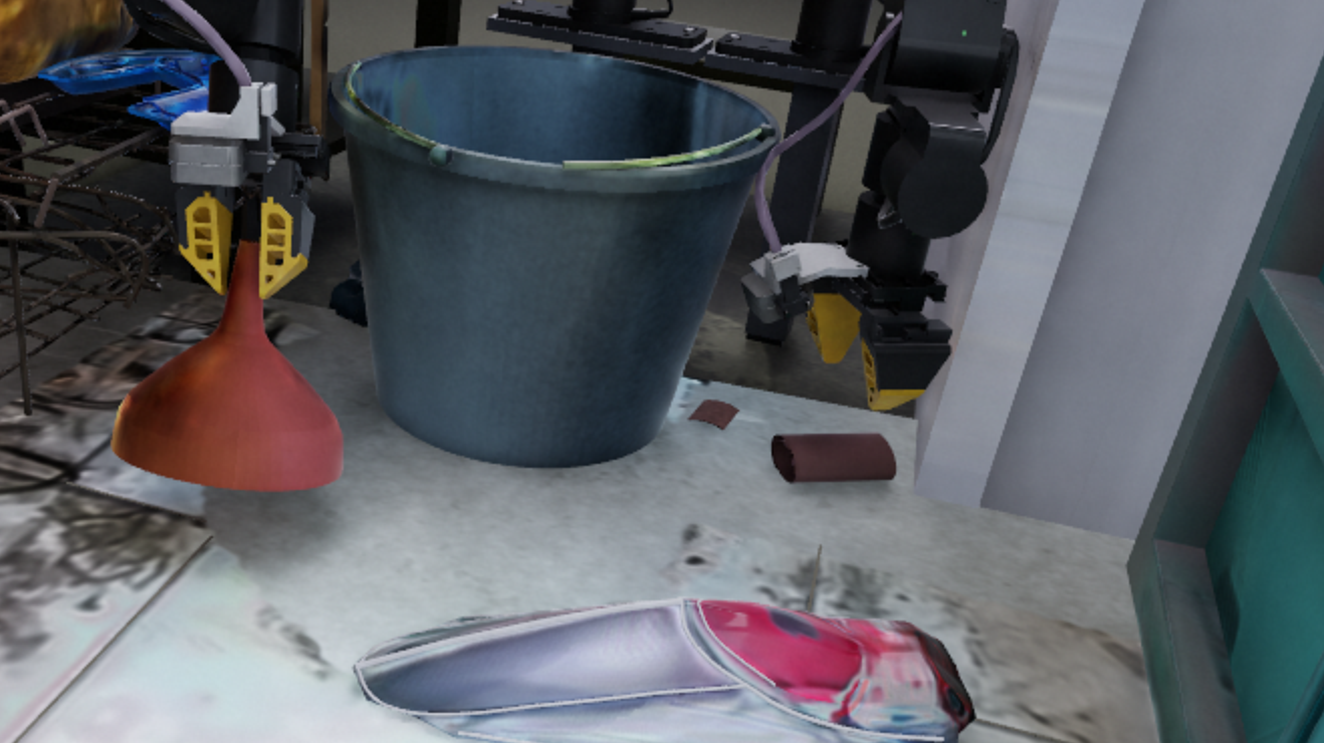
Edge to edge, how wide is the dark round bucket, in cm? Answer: 27.3 cm
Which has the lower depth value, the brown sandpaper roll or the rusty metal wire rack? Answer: The rusty metal wire rack
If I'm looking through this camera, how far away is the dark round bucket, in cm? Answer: 95.2 cm
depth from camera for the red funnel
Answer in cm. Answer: 84.5 cm
